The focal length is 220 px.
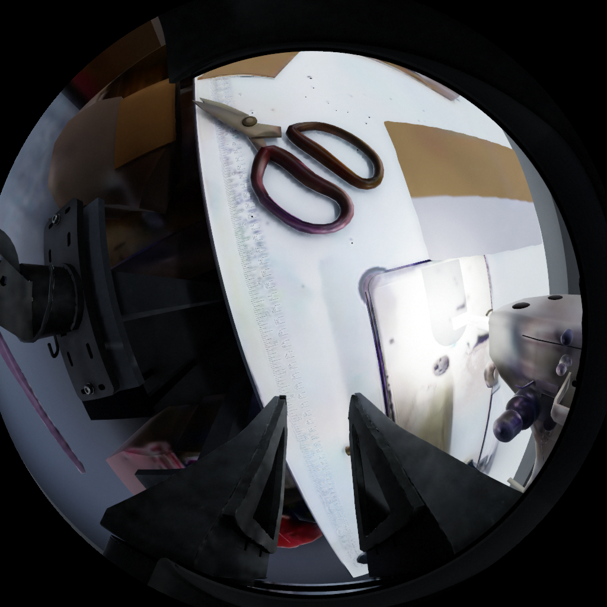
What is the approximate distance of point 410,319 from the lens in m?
0.198

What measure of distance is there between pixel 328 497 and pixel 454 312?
0.270m

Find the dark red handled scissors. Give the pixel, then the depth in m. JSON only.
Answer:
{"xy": [256, 138], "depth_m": 0.162}

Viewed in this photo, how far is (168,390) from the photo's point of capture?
0.595 meters

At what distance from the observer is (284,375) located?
0.611ft

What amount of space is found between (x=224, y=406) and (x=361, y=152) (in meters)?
0.597

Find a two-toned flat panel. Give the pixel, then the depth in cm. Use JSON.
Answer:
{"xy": [468, 210], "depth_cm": 19.8}

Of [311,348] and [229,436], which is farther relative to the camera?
[229,436]

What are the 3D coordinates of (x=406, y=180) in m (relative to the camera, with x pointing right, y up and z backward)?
(0.106, 0.126, -0.187)

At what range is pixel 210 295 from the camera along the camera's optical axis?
59.8cm

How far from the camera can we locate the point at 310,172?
16.6 cm

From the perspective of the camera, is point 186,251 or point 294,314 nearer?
point 294,314

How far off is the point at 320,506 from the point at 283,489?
9.38 inches

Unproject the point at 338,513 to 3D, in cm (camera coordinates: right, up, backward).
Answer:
(4.8, -29.0, -20.7)

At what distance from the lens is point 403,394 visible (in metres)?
0.203

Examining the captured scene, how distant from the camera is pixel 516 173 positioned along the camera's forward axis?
21.3 centimetres

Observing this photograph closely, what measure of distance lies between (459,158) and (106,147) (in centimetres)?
71.7

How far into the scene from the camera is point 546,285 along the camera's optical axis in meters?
0.239

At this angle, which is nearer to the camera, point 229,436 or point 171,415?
point 229,436
